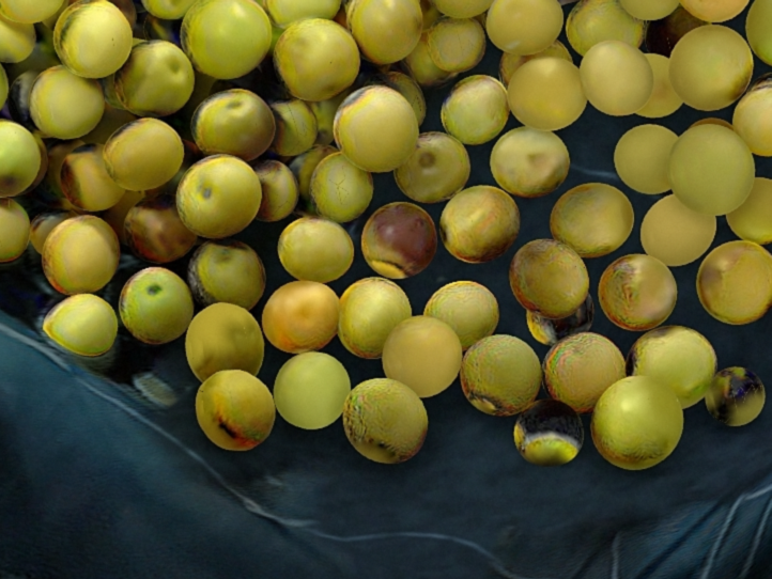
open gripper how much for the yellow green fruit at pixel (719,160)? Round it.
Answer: 4 centimeters
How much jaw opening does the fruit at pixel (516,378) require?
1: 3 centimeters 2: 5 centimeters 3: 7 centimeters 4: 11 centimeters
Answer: 1
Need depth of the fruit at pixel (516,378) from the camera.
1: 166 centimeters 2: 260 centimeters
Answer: 1
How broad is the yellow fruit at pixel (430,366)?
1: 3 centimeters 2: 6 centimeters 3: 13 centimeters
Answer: 1
